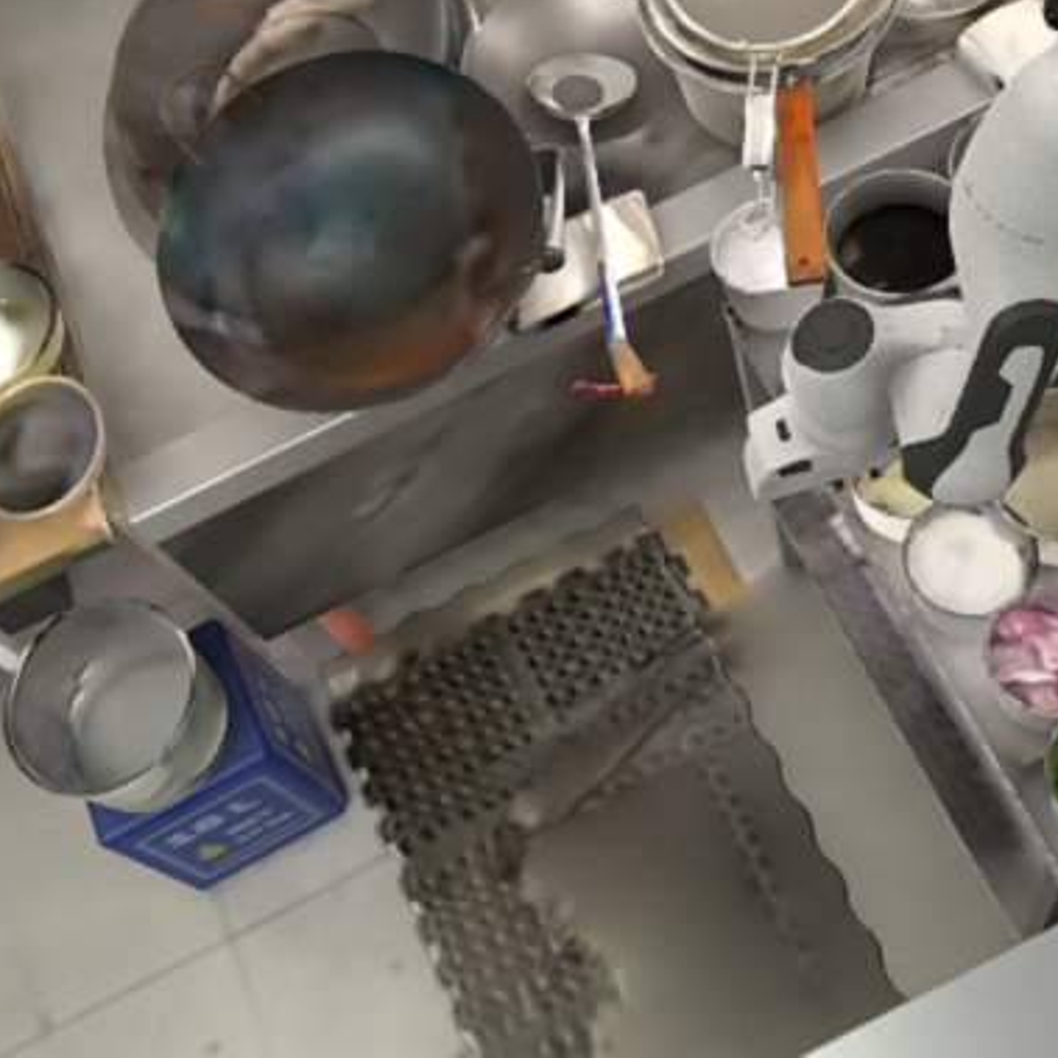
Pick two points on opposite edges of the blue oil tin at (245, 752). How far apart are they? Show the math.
Physical span ≈ 32.9 cm
Edges: (170, 878), (289, 681)
Apparent span = √((289 − 170)² + (878 − 681)²) = 230 px
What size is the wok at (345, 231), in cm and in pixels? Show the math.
Physical span ≈ 42.9 cm
Edges: (156, 231), (540, 231)
Apparent span = 540 − 156 = 384 px
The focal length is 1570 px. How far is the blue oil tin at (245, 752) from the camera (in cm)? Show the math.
Depth = focal length × physical span / apparent span = 1570 × 32.9 / 230 = 224.6 cm
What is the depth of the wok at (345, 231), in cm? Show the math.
Depth = focal length × physical span / apparent span = 1570 × 42.9 / 384 = 175.4 cm
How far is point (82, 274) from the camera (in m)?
2.005
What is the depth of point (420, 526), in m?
2.067
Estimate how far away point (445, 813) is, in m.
2.340
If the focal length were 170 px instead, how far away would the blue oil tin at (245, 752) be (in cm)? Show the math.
Depth = focal length × physical span / apparent span = 170 × 32.9 / 230 = 24.3 cm
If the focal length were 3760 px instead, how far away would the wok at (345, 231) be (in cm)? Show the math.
Depth = focal length × physical span / apparent span = 3760 × 42.9 / 384 = 420.1 cm
